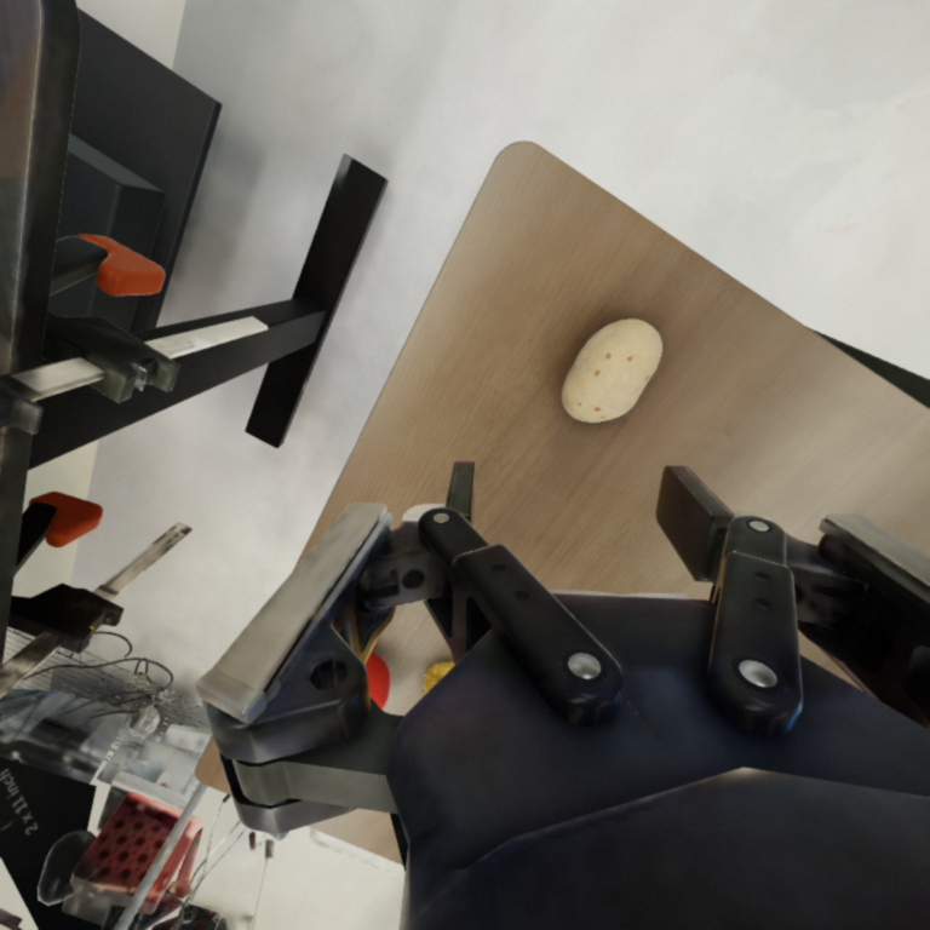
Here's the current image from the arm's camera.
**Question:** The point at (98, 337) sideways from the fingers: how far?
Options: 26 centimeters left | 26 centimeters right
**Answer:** 26 centimeters left

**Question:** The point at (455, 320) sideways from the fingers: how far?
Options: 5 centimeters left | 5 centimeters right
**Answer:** 5 centimeters left

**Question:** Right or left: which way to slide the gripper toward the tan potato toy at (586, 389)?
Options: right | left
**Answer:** right

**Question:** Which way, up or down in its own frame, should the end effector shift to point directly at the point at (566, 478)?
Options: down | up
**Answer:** down

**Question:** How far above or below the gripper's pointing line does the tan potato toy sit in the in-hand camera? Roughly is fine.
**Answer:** 1 centimeter up

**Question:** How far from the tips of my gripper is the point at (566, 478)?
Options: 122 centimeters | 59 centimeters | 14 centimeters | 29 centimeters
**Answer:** 14 centimeters

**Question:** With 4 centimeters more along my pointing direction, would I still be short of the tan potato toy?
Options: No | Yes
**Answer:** Yes

